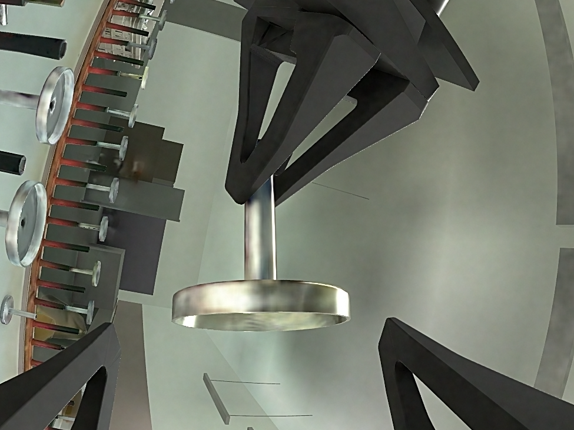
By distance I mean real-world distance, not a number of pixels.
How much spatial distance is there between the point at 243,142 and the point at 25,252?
211 millimetres

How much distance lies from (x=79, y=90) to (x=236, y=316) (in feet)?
2.921

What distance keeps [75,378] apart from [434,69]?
0.179m

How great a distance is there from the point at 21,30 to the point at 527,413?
666mm

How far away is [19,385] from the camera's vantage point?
56 mm

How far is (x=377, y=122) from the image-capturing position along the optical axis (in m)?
0.127

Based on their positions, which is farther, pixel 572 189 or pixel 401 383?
pixel 572 189

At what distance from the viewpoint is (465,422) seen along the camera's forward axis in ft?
0.206

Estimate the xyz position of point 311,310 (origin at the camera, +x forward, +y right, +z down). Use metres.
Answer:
(0.100, 0.007, 0.028)

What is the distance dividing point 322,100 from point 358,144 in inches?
1.21

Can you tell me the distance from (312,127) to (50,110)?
23.6 cm

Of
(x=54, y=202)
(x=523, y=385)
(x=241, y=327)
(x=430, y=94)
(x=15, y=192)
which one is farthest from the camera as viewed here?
(x=54, y=202)

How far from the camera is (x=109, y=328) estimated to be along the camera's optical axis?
9.8cm

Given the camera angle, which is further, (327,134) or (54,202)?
(54,202)

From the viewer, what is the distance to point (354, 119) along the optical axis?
130 mm

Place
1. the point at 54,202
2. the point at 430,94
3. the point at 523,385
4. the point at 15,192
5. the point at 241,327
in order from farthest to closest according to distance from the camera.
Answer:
the point at 54,202 → the point at 15,192 → the point at 241,327 → the point at 430,94 → the point at 523,385

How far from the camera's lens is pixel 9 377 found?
595mm

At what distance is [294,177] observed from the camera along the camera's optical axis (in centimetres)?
14.3

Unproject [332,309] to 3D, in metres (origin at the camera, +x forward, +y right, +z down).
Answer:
(0.106, 0.014, 0.029)

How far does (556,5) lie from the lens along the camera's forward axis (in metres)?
0.847

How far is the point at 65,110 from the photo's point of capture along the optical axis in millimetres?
263

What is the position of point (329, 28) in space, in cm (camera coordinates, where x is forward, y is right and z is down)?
(9.2, 1.3, -5.3)
